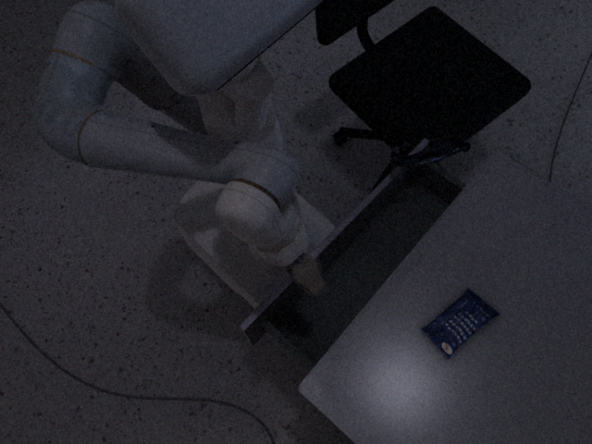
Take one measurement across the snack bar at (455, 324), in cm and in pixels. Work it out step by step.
Actual span ≈ 11.7 cm
Edges: (435, 343), (483, 300)
Span in the image = √((483 - 435)² + (343 - 300)²) = 64 px
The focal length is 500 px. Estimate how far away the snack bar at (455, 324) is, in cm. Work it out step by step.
Depth = focal length · actual span / span in the image = 500 · 11.7 / 64 = 91.4 cm
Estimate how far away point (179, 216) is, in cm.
162.8
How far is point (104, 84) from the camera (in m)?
0.78
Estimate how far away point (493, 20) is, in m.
2.18
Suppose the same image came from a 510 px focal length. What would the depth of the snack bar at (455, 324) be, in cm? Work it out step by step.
Depth = focal length · actual span / span in the image = 510 · 11.7 / 64 = 93.2 cm
